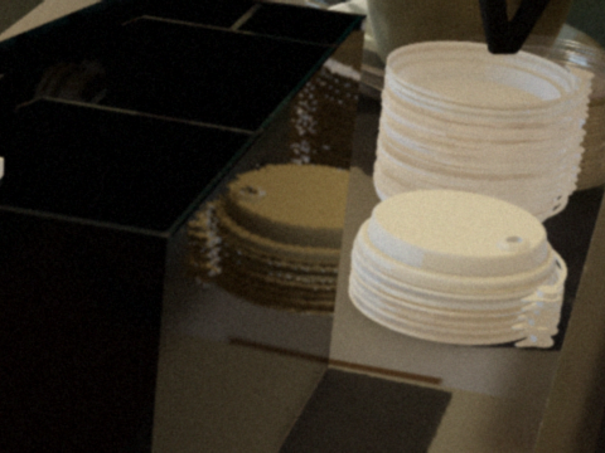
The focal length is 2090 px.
Quick check: how far is point x=117, y=131 from point x=390, y=212 in cm? Just the number.
Answer: 26.6
Out of point x=253, y=368 and point x=446, y=53, which one is the farther away?
Answer: point x=446, y=53
farther from camera: point x=117, y=131 than point x=390, y=212? True or false?
Answer: False.
how far away is point x=148, y=376 from the camera in this shot
In cm, please. Just the number.
Answer: 60.6
Point x=253, y=368 and point x=437, y=306: distance in cm? Just the number.
Answer: 18.7
